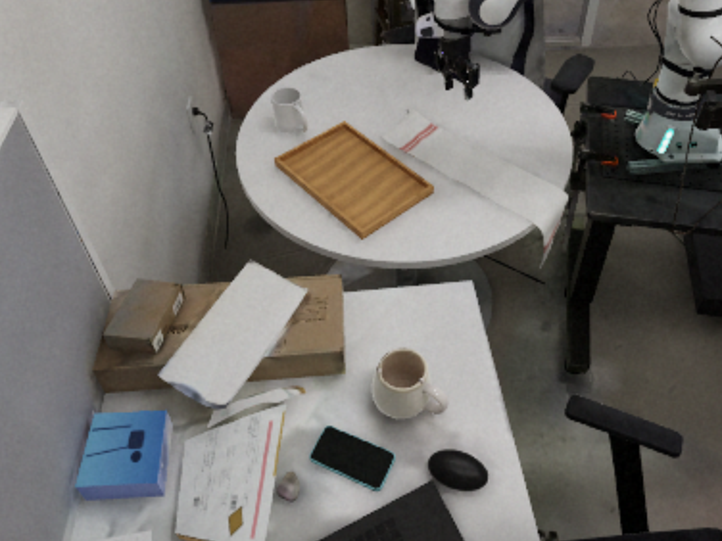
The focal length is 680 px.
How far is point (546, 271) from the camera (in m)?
2.460
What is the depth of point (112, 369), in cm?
122.0
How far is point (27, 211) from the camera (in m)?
1.029
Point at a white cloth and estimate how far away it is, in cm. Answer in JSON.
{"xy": [530, 200], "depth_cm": 165.1}
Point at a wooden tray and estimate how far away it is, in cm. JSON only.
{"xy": [346, 173], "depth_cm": 171.8}
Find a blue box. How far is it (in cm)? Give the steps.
Position in the image: (112, 449)
Endpoints: (123, 412), (123, 498)
Span in pixels = 498 - 412 = 86 px
Actual span: about 13.8 cm
Depth = focal length * actual span / span in pixels = 680 * 13.8 / 86 = 109.1 cm
